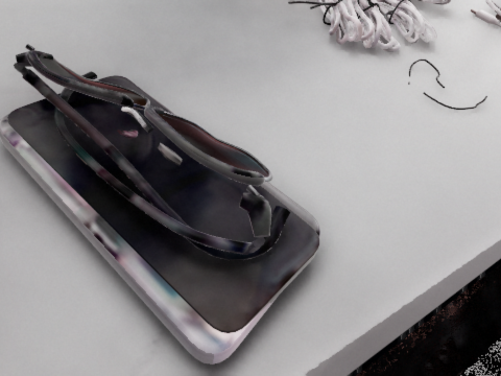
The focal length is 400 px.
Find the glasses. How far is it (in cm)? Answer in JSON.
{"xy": [184, 131], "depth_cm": 15.3}
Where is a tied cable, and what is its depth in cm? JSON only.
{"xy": [411, 22], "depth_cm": 31.8}
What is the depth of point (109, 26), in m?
0.27
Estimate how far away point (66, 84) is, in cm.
15.7
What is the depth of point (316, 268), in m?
0.16
